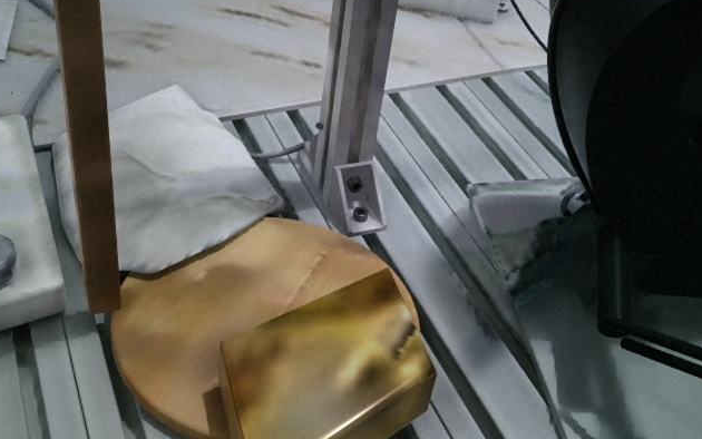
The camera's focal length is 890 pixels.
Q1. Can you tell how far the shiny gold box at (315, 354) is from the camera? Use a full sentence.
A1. The estimated depth of the shiny gold box at (315, 354) from the camera is 440 millimetres.

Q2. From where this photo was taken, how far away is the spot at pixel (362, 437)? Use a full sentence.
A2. The estimated depth of the spot at pixel (362, 437) from the camera is 426 millimetres.

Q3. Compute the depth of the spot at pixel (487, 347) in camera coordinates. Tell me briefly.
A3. The spot at pixel (487, 347) sits 526 millimetres from the camera.

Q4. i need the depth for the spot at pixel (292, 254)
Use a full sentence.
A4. The spot at pixel (292, 254) lies at roughly 548 millimetres from the camera.

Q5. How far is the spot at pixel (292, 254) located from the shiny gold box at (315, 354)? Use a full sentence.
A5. Measured in 3D, the distance from the spot at pixel (292, 254) to the shiny gold box at (315, 354) is 119 millimetres.

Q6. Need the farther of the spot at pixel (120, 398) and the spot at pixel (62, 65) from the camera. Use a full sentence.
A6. Between the spot at pixel (120, 398) and the spot at pixel (62, 65), the one lying at greater depth is the spot at pixel (120, 398).

